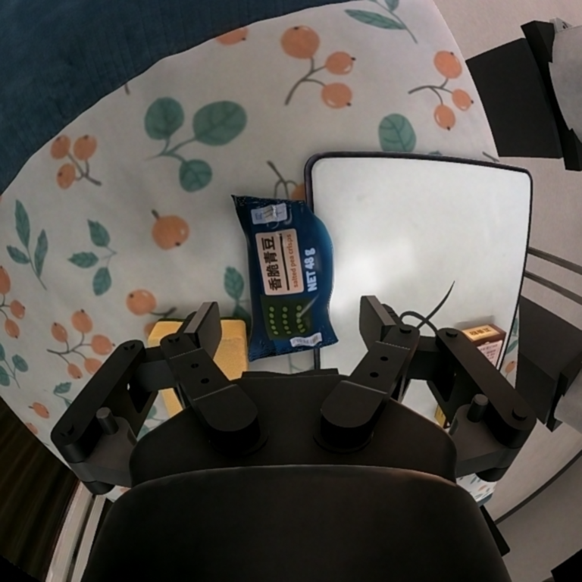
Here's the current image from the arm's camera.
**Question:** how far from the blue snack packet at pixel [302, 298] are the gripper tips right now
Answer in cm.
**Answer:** 2.8cm

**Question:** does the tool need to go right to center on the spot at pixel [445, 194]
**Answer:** yes

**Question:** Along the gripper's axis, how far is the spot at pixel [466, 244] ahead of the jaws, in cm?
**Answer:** 7.3cm

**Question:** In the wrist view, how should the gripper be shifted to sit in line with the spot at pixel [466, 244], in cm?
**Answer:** right: 15.1cm / up: 2.7cm

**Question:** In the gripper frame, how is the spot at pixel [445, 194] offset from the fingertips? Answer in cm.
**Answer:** right: 12.2cm / up: 6.7cm / forward: 6.9cm

